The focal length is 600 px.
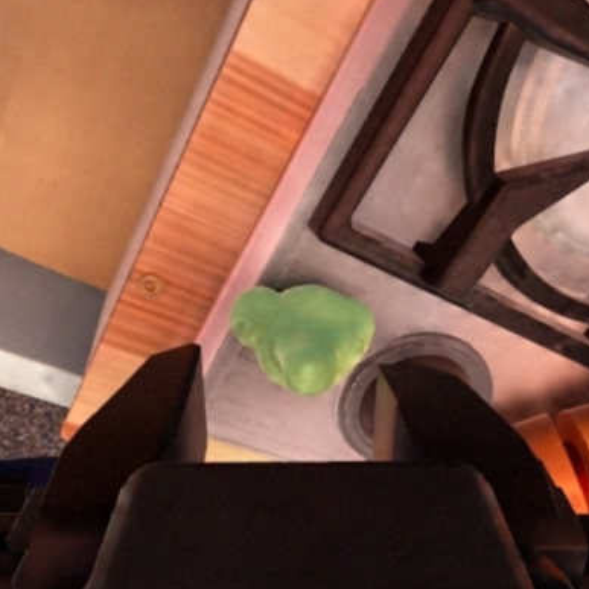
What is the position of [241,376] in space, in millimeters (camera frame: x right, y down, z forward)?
(-15, 24, 171)

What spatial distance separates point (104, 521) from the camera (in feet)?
0.230

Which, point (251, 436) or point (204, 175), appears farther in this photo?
point (251, 436)

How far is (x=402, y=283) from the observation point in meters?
0.166

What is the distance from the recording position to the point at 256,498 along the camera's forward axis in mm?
42

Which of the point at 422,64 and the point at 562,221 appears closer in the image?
the point at 422,64

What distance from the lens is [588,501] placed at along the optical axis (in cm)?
17.2

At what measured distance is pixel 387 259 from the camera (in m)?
0.151

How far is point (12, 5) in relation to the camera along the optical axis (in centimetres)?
20.2

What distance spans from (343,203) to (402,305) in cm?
4.1

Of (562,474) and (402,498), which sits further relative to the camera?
(562,474)

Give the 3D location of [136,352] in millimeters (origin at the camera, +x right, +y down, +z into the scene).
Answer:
(-46, 17, 176)

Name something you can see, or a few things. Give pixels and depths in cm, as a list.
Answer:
- green broccoli (291,334): 13.6 cm

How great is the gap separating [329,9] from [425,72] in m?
0.030

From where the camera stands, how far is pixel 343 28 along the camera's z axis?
0.480 ft

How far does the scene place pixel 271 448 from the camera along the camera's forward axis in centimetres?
18.4

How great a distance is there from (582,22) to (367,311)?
0.075m
